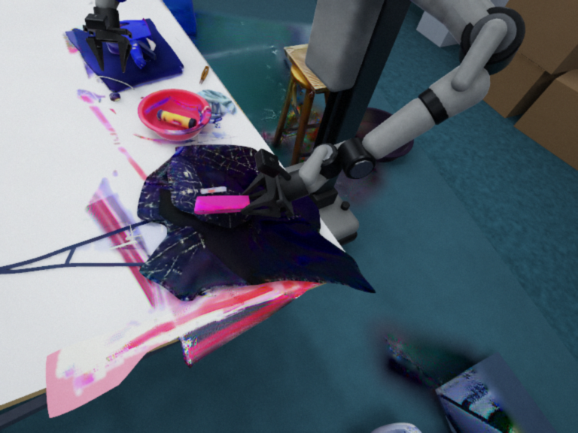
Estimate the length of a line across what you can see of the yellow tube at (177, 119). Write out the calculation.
Real span ≈ 8.7 cm
Endpoints: (157, 114), (188, 123)
Span in pixels = √((188 − 157)² + (123 − 114)²) = 32 px
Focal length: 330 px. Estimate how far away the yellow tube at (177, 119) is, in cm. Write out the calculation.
Depth = focal length × real span / span in pixels = 330 × 8.7 / 32 = 89.7 cm
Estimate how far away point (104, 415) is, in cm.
113.0
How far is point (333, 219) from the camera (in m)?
1.544
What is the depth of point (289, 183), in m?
0.646
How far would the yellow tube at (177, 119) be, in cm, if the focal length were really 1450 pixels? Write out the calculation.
Depth = focal length × real span / span in pixels = 1450 × 8.7 / 32 = 394.2 cm
